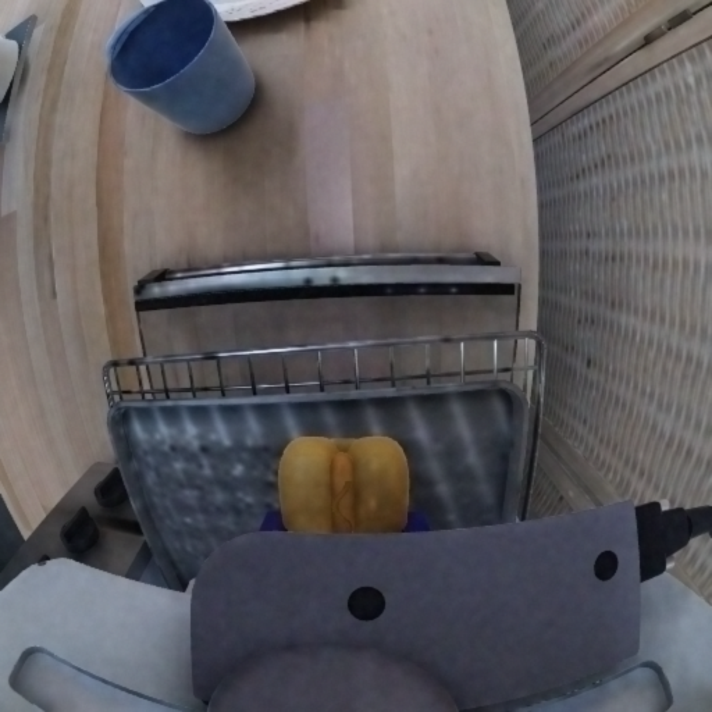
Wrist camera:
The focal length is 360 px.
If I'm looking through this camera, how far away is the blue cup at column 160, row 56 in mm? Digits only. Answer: 177
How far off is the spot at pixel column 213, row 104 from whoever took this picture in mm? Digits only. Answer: 194
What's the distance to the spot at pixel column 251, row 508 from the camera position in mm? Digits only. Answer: 206
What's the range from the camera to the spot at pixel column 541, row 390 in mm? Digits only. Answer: 187
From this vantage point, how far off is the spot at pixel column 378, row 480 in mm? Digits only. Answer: 121
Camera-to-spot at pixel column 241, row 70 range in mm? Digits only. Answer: 189
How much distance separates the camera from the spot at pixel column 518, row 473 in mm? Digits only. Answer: 185
